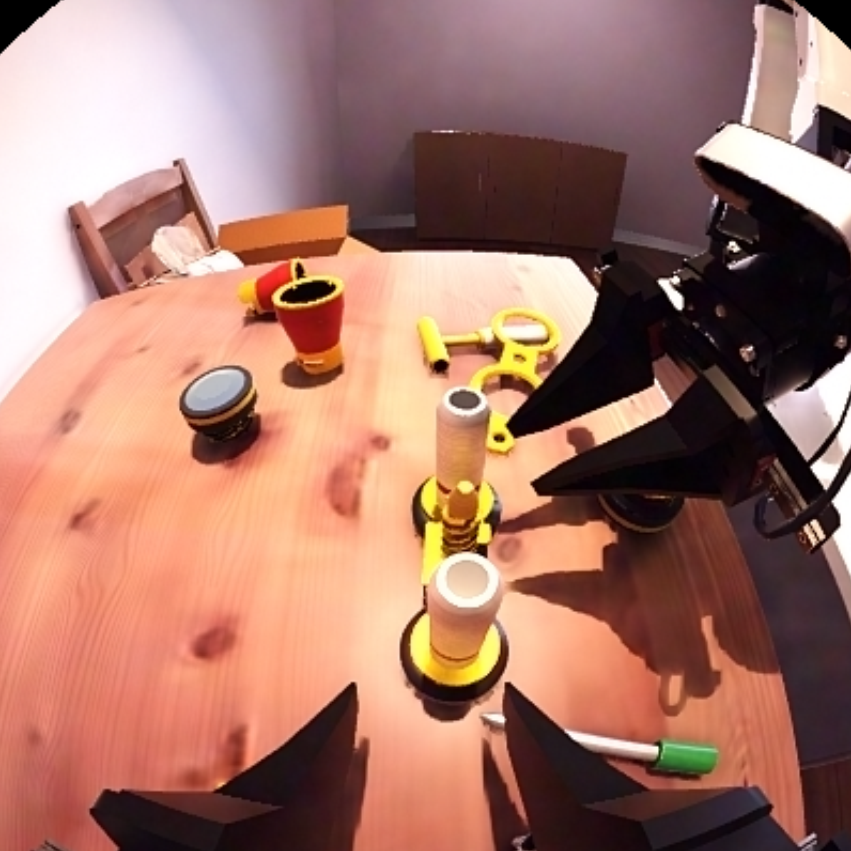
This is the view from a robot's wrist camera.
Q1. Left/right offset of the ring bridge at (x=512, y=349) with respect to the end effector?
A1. It's 6.0 cm right.

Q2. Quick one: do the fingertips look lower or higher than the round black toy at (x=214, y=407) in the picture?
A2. The fingertips are lower in the picture.

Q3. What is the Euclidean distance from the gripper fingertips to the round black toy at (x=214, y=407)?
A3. 20.0 cm.

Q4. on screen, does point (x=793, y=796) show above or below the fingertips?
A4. In the image, point (x=793, y=796) is below the fingertips.

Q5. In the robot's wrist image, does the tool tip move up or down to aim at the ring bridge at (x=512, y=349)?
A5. Shift up.

